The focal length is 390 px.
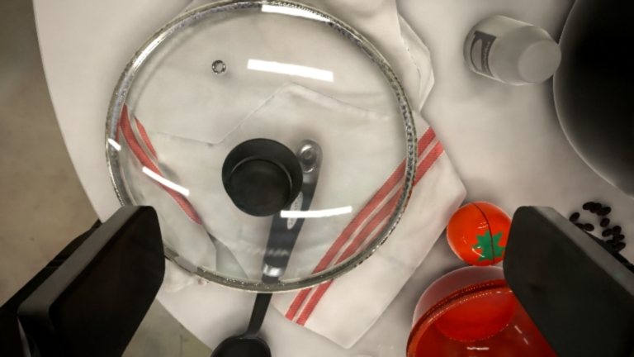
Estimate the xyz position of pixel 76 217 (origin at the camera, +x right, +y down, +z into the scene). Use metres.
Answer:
(-0.741, 0.121, 1.196)

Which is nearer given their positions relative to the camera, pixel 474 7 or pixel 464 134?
pixel 474 7

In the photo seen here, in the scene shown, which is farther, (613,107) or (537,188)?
(537,188)

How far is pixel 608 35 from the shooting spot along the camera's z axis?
244 millimetres

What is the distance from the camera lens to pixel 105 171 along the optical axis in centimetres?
34.2

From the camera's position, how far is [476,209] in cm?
34.8

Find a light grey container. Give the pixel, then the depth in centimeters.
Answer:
(484, 53), 27.4 centimeters

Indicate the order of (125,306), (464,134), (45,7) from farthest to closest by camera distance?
1. (464,134)
2. (45,7)
3. (125,306)

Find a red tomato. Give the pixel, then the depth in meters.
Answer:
[471,241], 0.341 meters

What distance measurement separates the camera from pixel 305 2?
278mm

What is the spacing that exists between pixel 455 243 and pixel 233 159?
212mm

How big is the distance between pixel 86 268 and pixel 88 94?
0.967 ft

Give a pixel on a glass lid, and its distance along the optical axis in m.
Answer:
(257,135), 0.280 m

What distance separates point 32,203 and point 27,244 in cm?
15.9

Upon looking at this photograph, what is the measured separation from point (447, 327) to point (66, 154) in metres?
1.115

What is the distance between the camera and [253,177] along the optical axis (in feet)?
0.857

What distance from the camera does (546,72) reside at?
24.7 centimetres

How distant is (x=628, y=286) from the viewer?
2.45 inches

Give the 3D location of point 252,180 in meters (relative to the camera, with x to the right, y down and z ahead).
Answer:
(-0.044, 0.001, 0.262)

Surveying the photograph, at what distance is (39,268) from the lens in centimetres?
127.3
